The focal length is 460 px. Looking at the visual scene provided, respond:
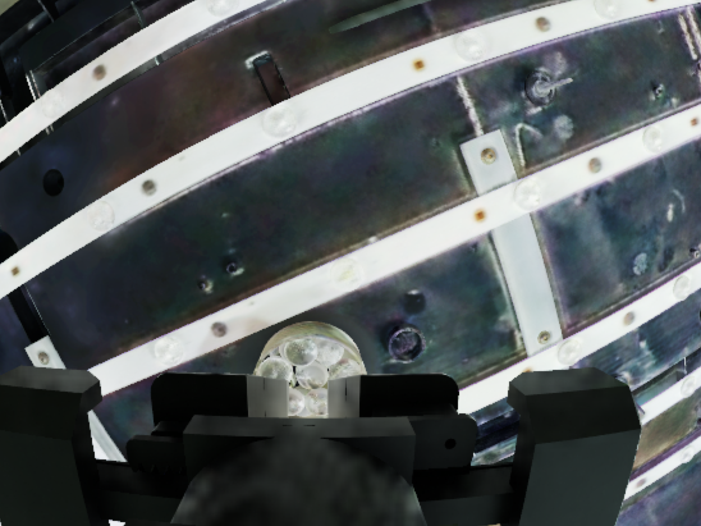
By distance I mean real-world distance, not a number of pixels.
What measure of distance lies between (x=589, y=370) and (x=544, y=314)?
0.111 m

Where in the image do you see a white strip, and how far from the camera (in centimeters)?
(109,72), 18.5 centimeters

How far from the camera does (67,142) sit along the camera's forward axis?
0.194 meters

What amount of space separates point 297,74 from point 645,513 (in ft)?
1.274

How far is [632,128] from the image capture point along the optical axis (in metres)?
0.211

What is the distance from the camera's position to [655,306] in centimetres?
23.0

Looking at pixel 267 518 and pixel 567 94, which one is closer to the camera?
pixel 267 518

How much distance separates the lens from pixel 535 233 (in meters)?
0.220

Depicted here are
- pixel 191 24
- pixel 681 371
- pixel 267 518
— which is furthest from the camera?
pixel 681 371

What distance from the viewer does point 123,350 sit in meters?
0.217

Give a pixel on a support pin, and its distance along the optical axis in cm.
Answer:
(545,88), 19.3 cm

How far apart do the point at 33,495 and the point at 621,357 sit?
29.3cm

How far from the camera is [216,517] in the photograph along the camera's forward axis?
2.37 inches

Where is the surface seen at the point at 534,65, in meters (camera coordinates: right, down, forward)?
(0.092, -0.098, 0.201)

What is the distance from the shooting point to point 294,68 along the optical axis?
0.194 m

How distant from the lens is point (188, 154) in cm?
19.5

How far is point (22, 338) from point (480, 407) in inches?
10.38

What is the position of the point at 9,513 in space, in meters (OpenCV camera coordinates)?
(-0.093, 0.068, 0.086)

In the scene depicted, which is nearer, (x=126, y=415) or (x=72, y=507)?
(x=72, y=507)
